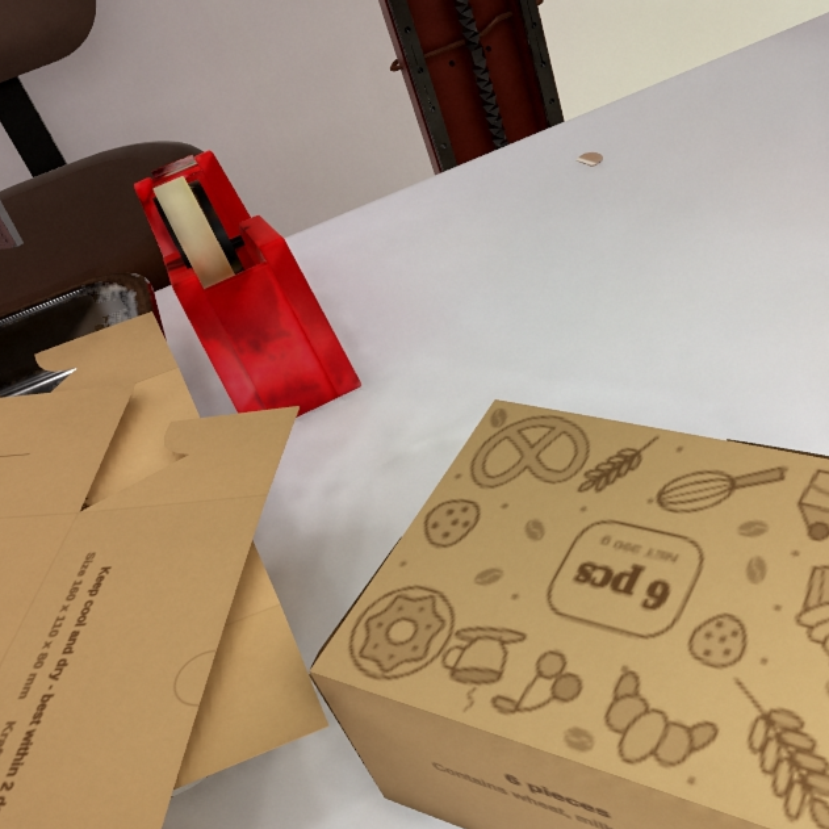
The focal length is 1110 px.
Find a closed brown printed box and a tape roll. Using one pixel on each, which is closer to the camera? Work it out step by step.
Closed brown printed box: at (618, 690), depth ~ 31.1 cm
Tape roll: at (204, 224), depth ~ 52.4 cm
Compare the depths: 31.1 < 52.4
Answer: closed brown printed box
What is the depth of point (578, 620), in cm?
33.1
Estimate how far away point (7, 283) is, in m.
1.481
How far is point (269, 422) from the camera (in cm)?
44.7
